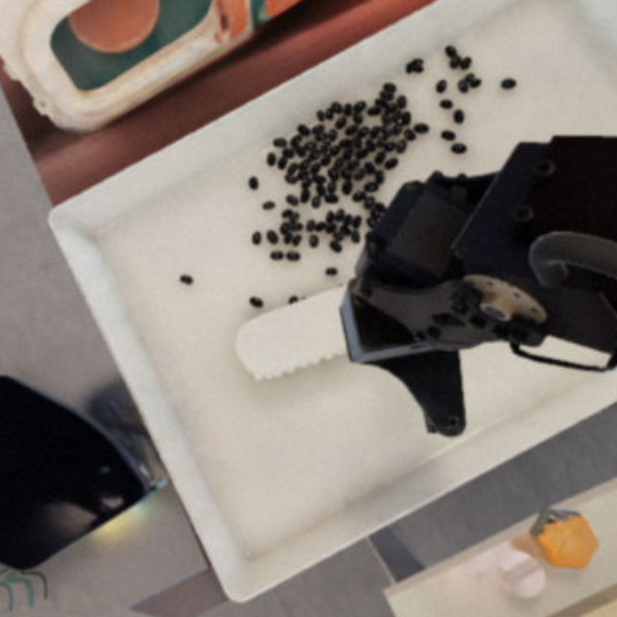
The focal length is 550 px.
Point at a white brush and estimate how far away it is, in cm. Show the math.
Position in the image: (290, 342)
Edges: (286, 305), (307, 364)
Size in pixels = √((307 − 286)² + (364 − 305)²) = 63 px
True size ≈ 3.6 cm
Depth = focal length × true size / size in pixels = 550 × 3.6 / 63 = 31.4 cm
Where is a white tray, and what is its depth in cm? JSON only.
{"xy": [278, 441], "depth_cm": 33.3}
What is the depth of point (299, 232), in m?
0.355
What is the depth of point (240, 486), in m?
0.330
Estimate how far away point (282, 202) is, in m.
0.360
